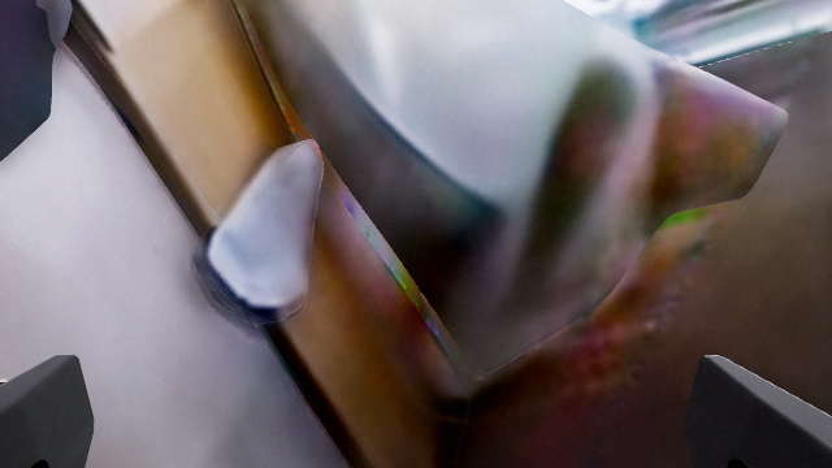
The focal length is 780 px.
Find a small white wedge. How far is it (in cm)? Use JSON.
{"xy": [232, 260], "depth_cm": 65.3}
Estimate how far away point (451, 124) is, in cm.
74.0
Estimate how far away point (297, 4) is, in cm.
66.0
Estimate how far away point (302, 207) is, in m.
0.73
